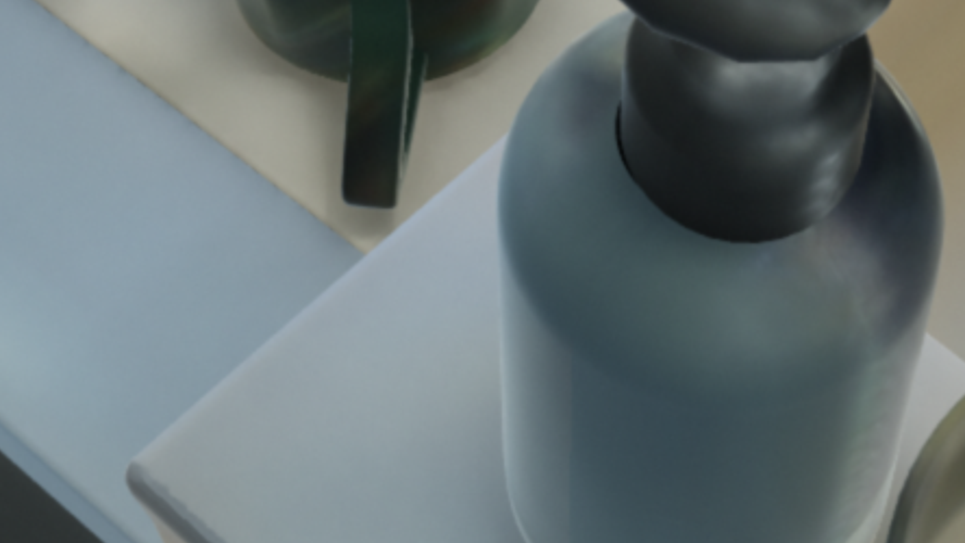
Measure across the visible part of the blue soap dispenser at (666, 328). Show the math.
True span: about 6.4 cm
Edge pixels: (497, 294), (914, 378)
Apparent span = sqrt((914 - 497)^2 + (378 - 294)^2) = 425 px
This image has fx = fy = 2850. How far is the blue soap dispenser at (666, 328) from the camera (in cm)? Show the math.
Depth = focal length * true span / apparent span = 2850 * 6.4 / 425 = 42.9 cm
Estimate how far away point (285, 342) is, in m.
0.52
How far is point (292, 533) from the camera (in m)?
0.50
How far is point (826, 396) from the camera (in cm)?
41.0
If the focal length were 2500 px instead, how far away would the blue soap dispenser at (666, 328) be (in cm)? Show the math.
Depth = focal length * true span / apparent span = 2500 * 6.4 / 425 = 37.6 cm
